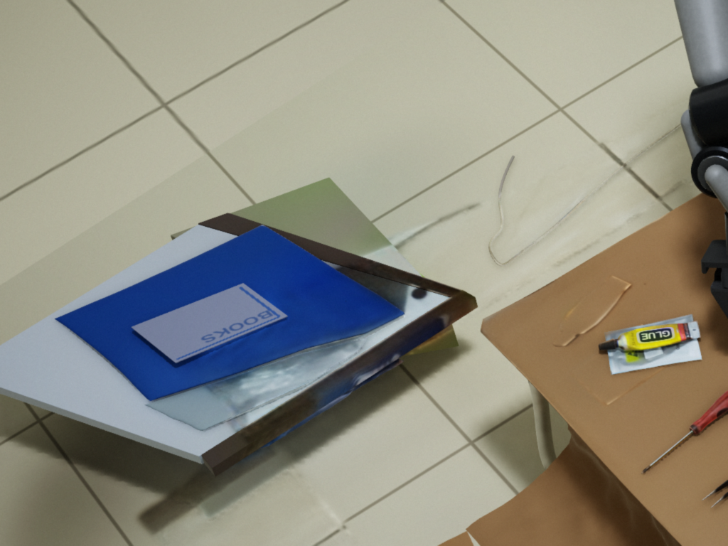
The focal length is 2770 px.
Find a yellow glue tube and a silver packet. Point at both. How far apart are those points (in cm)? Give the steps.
Yellow glue tube: at (636, 342), depth ≈ 304.2 cm
Silver packet: at (689, 347), depth ≈ 303.5 cm
Difference in the image plane ≈ 5.7 cm
Depth difference = 304.2 - 303.5 = 0.7 cm
Total distance = √(difference in the image plane² + depth difference²) = √(5.7² + 0.7²) = 5.7 cm
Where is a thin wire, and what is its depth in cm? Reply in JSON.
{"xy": [508, 261], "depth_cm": 353.3}
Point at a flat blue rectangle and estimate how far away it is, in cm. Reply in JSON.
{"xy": [263, 288], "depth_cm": 340.0}
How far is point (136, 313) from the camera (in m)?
3.43
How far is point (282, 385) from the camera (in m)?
3.29
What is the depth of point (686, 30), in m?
2.90
